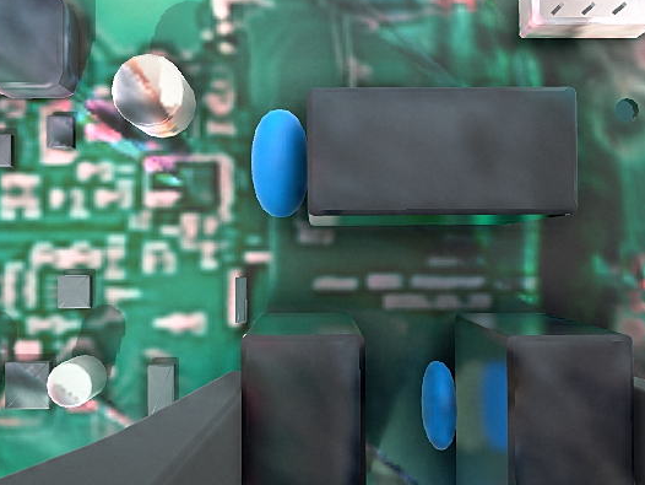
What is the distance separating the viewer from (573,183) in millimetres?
75

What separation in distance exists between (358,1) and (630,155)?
44 millimetres

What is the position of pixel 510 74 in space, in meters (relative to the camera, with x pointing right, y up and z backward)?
(0.027, 0.024, -0.103)

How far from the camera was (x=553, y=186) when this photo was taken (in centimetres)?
7.5

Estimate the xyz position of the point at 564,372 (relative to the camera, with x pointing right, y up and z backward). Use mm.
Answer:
(25, -13, -74)

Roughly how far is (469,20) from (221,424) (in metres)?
0.07

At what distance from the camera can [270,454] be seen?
73 millimetres

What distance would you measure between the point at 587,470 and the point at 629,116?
0.415 feet

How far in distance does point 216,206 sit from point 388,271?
0.03 meters

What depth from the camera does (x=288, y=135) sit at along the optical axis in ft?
0.27

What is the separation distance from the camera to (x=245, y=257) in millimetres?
102

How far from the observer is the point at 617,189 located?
10.2 centimetres

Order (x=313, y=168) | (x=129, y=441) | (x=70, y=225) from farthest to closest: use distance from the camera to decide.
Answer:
1. (x=70, y=225)
2. (x=313, y=168)
3. (x=129, y=441)

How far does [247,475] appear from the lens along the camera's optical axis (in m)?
0.07

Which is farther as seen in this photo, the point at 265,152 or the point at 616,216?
the point at 616,216

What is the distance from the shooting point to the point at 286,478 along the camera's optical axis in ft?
0.24

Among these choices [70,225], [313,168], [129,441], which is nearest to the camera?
[129,441]

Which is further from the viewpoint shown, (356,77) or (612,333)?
(356,77)

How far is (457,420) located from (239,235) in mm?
40

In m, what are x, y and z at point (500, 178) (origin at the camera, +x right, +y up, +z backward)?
(0.019, 0.007, -0.075)

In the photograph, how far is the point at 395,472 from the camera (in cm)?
10.1

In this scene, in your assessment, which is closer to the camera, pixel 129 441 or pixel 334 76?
pixel 129 441

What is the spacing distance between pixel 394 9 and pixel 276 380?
0.188 feet
